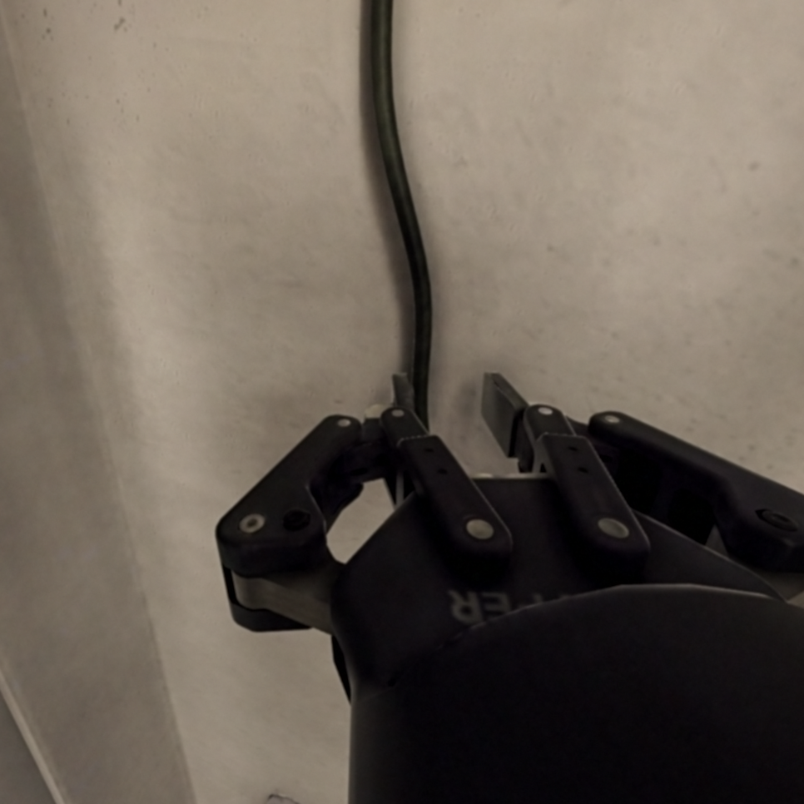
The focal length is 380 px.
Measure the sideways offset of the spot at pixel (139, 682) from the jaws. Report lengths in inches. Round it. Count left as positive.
+10
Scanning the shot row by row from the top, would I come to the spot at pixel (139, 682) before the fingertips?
no
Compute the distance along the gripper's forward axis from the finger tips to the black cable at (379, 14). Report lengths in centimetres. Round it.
1
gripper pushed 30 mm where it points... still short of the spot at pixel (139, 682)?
yes
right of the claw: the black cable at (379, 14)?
no
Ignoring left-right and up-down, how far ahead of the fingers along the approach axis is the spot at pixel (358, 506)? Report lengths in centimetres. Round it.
3
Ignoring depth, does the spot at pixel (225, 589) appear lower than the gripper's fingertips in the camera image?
yes
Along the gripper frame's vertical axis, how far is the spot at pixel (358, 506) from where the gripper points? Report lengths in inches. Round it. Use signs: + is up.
-4
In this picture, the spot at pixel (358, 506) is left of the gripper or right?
left
